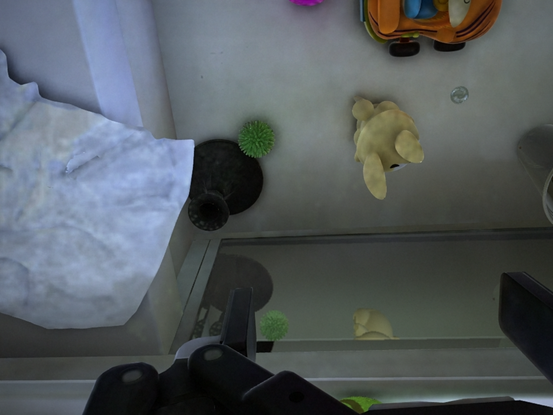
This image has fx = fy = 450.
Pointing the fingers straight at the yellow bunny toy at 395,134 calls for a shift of 7.3 centimeters to the right and 3.3 centimeters up.
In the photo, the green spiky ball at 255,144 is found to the left of the gripper.
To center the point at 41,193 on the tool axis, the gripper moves 17.8 centimeters to the left and 0.9 centimeters up.
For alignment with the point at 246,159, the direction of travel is left.
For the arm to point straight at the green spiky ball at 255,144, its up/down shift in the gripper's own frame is 1.5 centimeters up.
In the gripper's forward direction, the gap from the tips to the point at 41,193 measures 12.1 centimeters.
